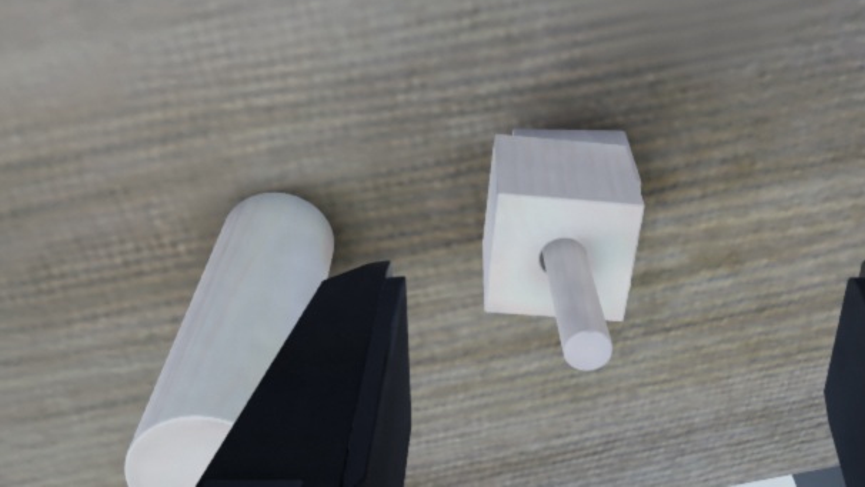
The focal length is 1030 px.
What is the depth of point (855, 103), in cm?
27.0
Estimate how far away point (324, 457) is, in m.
0.096
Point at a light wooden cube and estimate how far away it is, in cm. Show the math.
Position in the image: (540, 172)
Edges: (485, 222), (639, 236)
Apparent span = √((639 − 485)² + (236 − 222)²) = 155 px
Actual span ≈ 3.4 cm
Distance = focal length × actual span / apparent span = 1030 × 3.4 / 155 = 22.6 cm
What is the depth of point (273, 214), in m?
0.259
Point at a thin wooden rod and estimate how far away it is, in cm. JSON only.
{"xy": [588, 343], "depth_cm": 18.4}
